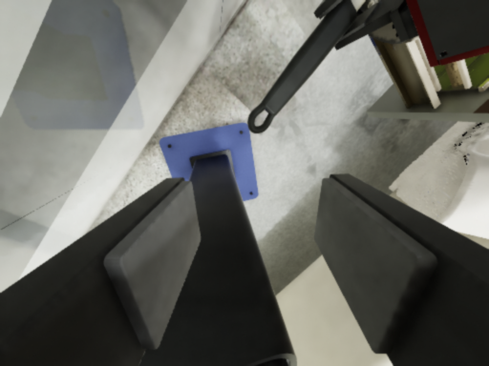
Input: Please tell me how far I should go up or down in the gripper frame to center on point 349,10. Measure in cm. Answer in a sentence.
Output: From the hand camera's perspective, point 349,10 is offset from the gripper centerline by 13.2 centimeters up.
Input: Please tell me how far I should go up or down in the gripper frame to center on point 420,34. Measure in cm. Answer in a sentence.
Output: From the hand camera's perspective, point 420,34 is offset from the gripper centerline by 9.4 centimeters up.
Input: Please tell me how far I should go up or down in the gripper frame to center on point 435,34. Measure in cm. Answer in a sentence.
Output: From the hand camera's perspective, point 435,34 is offset from the gripper centerline by 9.1 centimeters up.
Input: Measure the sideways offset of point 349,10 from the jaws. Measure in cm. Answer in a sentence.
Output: I need to move sideways to line up with point 349,10, and the move is 9.5 centimeters to the right.
